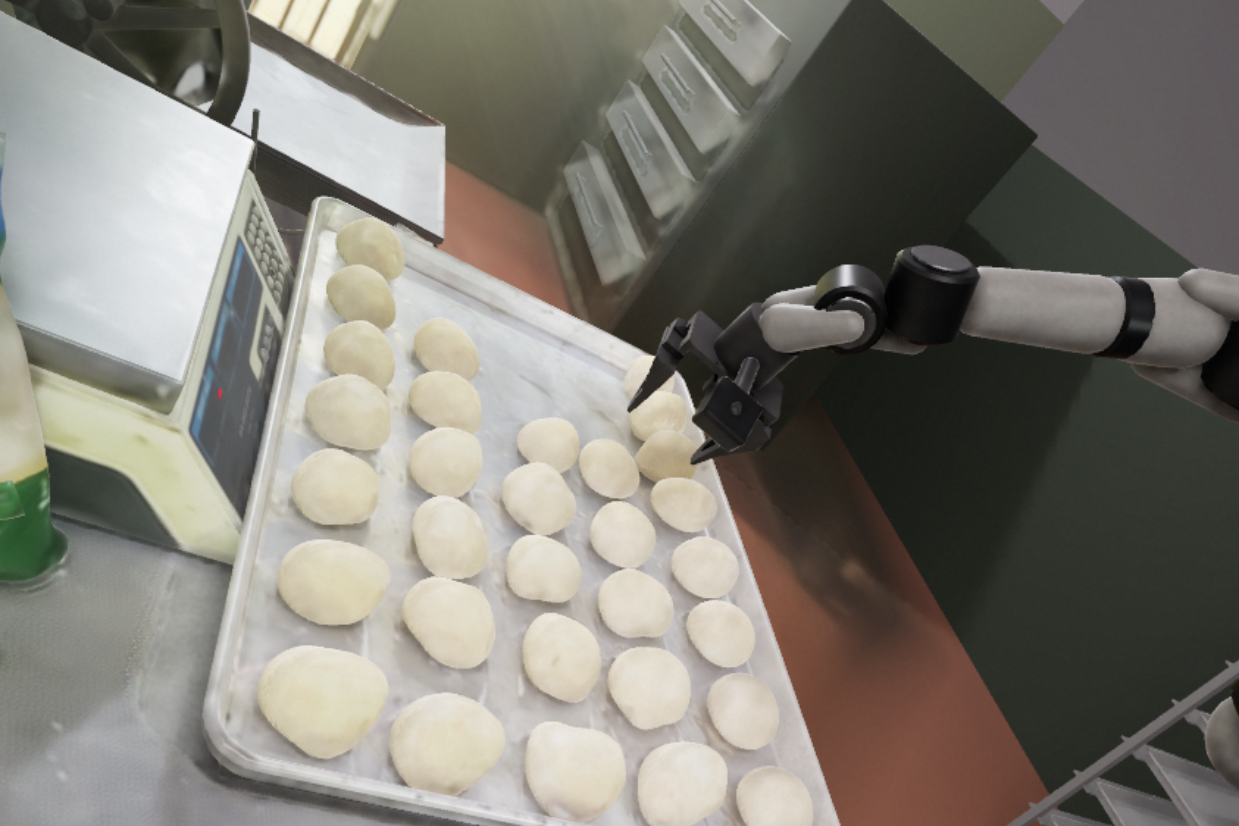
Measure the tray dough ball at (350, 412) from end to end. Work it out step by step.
Actual size: about 6.3 cm
Edges: (305, 412), (390, 412)
Apparent size = 390 - 305 = 85 px
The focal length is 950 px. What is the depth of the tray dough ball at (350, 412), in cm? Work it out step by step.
Depth = focal length * actual size / apparent size = 950 * 6.3 / 85 = 70.4 cm
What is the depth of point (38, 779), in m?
0.462
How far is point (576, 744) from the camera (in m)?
0.601
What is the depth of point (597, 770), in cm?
59.7
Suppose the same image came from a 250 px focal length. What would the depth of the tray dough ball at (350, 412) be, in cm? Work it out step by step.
Depth = focal length * actual size / apparent size = 250 * 6.3 / 85 = 18.5 cm
